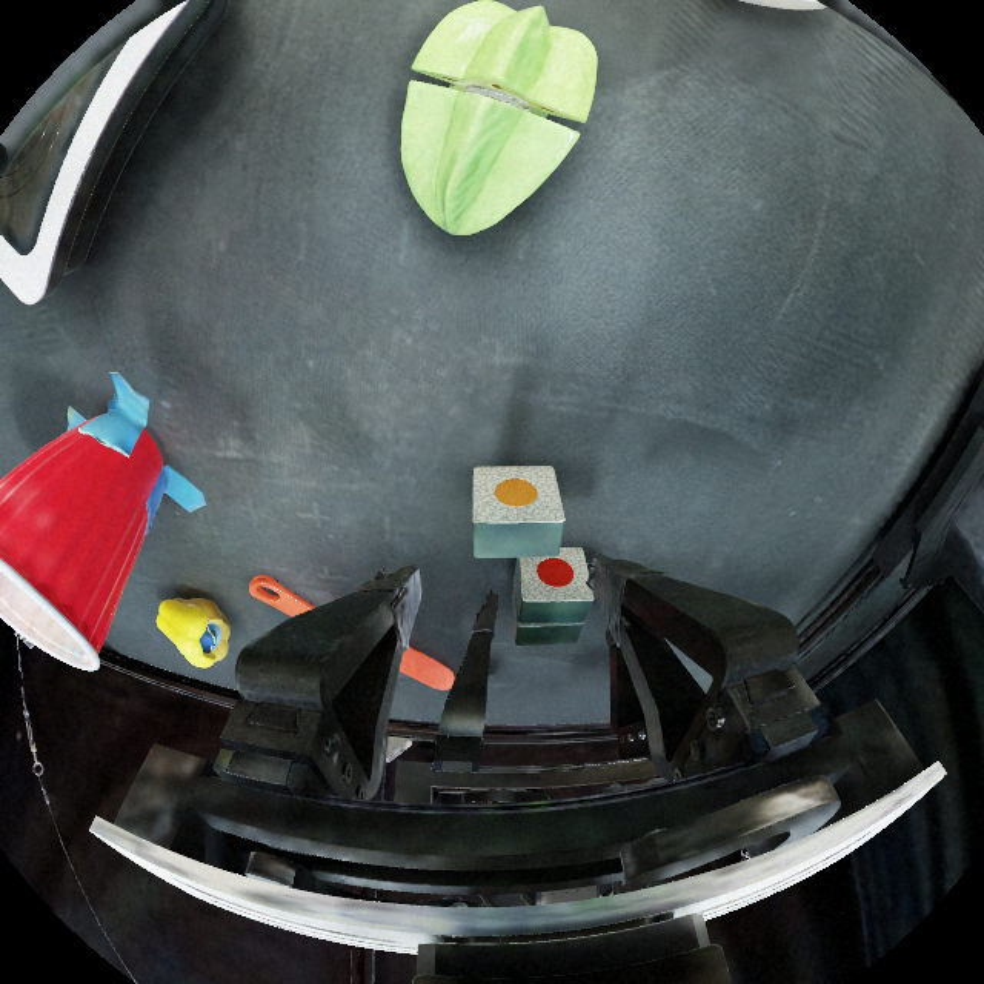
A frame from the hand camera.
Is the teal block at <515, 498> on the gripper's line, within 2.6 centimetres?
yes
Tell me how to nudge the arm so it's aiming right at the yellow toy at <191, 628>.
21.6 centimetres left / 10.0 centimetres down
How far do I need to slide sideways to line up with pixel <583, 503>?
4.4 centimetres right
